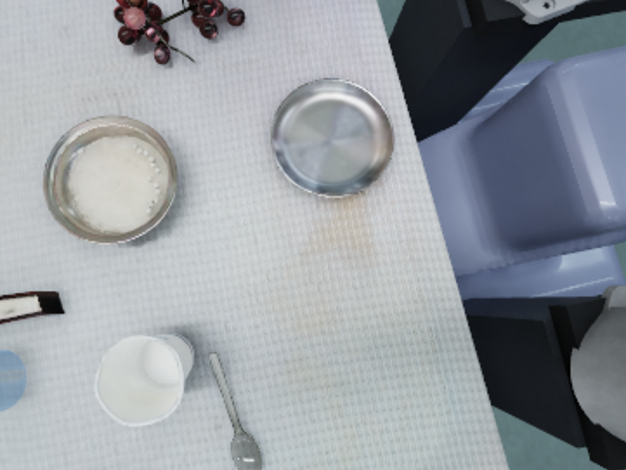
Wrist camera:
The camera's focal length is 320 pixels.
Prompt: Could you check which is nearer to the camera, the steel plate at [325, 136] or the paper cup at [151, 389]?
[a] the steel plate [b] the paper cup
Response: b

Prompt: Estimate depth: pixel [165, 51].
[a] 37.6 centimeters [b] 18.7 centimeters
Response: a

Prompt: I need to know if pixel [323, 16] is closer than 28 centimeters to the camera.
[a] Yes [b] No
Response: b

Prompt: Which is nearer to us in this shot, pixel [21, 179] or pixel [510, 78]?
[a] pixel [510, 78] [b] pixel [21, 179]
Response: b

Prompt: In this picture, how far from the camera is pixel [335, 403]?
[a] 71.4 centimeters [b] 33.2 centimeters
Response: b

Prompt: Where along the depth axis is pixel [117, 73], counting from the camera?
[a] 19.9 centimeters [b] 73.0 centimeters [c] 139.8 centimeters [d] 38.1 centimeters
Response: d

